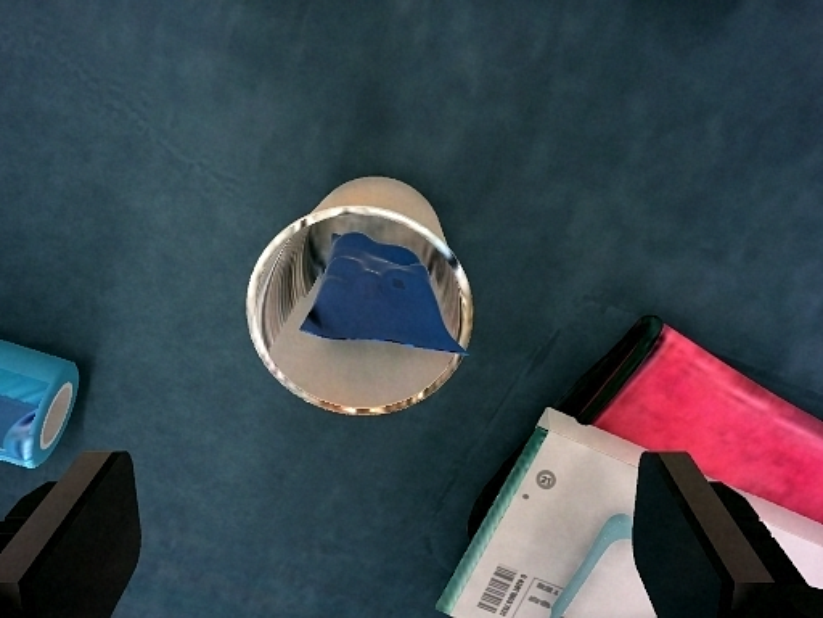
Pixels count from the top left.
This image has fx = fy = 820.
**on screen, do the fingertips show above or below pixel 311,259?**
below

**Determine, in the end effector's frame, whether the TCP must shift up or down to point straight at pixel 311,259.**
down

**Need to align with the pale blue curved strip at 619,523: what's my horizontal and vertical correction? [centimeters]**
right 9.5 cm; down 12.5 cm

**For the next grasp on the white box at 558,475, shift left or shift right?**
right

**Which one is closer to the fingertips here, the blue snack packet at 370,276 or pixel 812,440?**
the blue snack packet at 370,276

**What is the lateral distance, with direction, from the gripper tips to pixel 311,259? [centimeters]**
left 3.9 cm

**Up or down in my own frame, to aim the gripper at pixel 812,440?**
down

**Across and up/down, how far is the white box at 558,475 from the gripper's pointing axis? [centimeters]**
right 6.9 cm; down 10.7 cm

